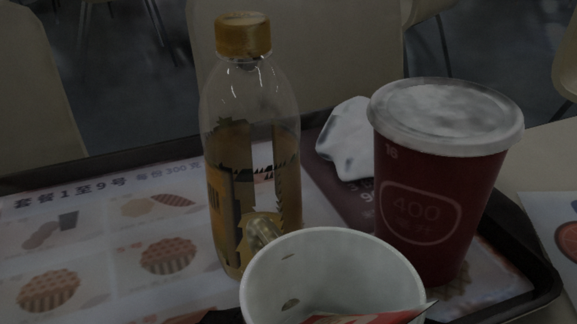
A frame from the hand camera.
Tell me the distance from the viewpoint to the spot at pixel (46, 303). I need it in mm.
321 mm
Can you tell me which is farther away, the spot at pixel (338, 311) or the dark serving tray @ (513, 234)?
the dark serving tray @ (513, 234)
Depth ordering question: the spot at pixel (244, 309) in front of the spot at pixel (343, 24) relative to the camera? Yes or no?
yes
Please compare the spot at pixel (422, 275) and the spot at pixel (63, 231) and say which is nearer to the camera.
the spot at pixel (422, 275)
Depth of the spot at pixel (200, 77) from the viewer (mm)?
593 mm
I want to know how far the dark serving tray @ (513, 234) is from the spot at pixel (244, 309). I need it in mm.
238 mm
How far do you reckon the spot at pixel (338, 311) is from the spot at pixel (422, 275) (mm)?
85 mm
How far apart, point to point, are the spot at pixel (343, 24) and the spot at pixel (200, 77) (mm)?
241 mm
